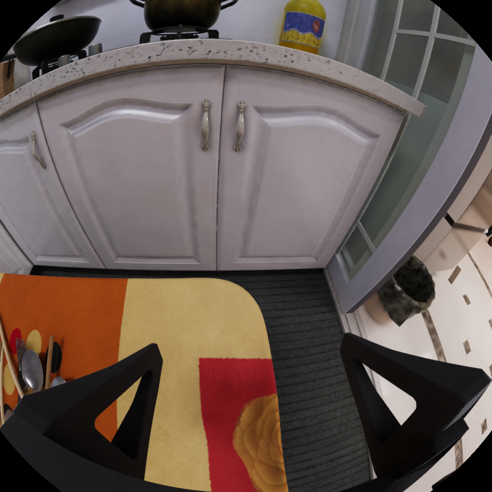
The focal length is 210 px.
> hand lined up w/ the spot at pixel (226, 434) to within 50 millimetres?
No.
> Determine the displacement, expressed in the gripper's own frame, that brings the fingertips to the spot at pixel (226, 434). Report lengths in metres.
Measured from the fingertips in the gripper's frame, the spot at pixel (226, 434) lies 0.021 metres left, 0.124 metres down and 0.006 metres forward.
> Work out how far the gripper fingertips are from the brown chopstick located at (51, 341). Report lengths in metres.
About 0.227 metres from the brown chopstick located at (51, 341).
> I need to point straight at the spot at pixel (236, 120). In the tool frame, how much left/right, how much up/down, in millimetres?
The in-plane displacement from the gripper axis to the spot at pixel (236, 120) amounts to 14 millimetres left and 221 millimetres up.
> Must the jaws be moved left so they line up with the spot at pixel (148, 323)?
Yes.
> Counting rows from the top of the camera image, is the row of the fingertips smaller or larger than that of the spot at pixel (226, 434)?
The row number is smaller for the fingertips.
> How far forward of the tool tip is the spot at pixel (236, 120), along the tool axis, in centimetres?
Something like 36.1 centimetres.
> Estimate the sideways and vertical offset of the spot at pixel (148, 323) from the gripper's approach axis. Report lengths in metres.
The in-plane displacement from the gripper axis to the spot at pixel (148, 323) amounts to 0.106 metres left and 0.057 metres down.
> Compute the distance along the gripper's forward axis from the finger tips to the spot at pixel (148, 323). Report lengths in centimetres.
Looks like 9.4 centimetres.
